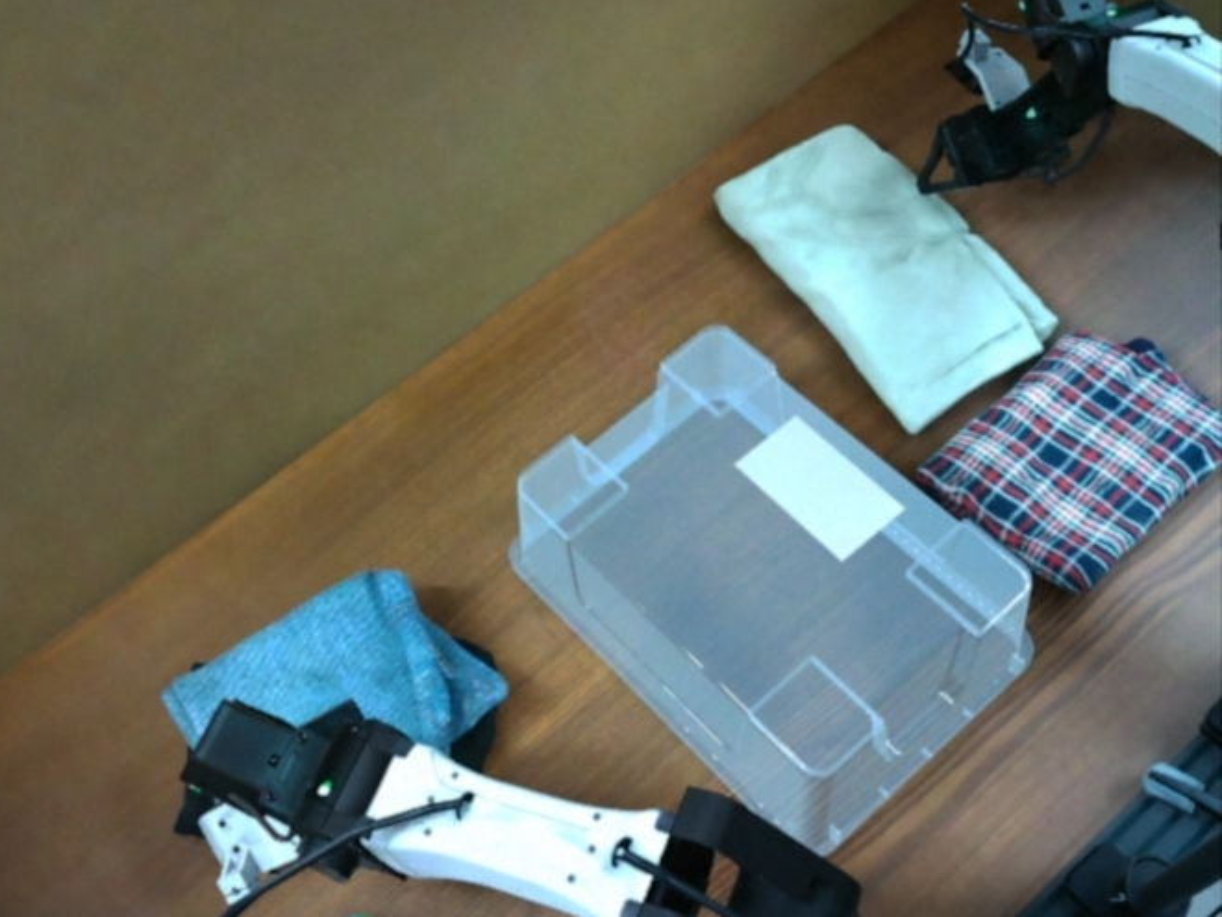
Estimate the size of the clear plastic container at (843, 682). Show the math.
Real size ≈ 37.5 cm
Edges: (622, 419), (944, 744)
Size in pixels = √((944 - 622)² + (744 - 419)²) = 458 px
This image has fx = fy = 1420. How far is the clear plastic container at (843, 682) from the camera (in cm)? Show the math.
Depth = focal length × real size / size in pixels = 1420 × 37.5 / 458 = 116.3 cm
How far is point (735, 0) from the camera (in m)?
1.382
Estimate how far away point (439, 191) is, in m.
1.273
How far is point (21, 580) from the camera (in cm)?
124.2
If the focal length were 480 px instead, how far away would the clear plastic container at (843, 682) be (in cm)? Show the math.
Depth = focal length × real size / size in pixels = 480 × 37.5 / 458 = 39.3 cm
